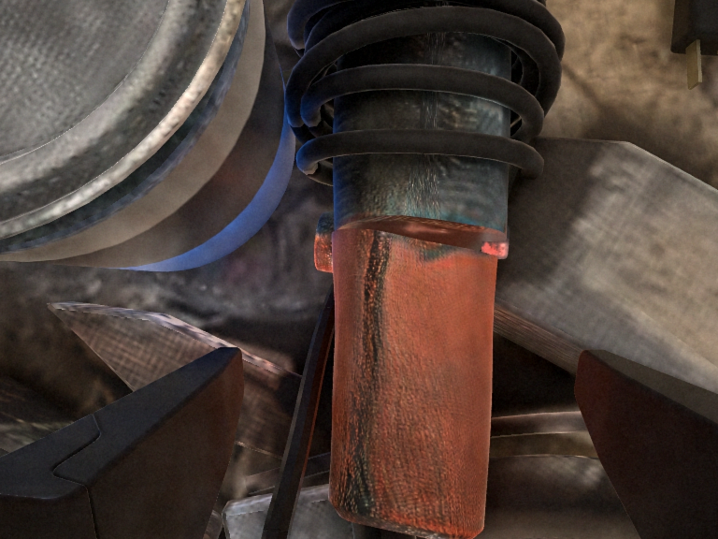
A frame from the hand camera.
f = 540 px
In this image, the depth of point column 472, row 385 is roughly 12.9 cm.
Out of point column 76, row 121 and point column 312, row 57, the one further from the camera is point column 312, row 57.
From the lens, point column 196, row 347 is about 18.1 cm away.
The depth of point column 450, row 397 is 12.7 cm.
Seen from the camera, point column 14, row 27 lies at a depth of 8.7 cm.
Along the camera's viewing axis, point column 414, row 33 is 13.0 cm out.
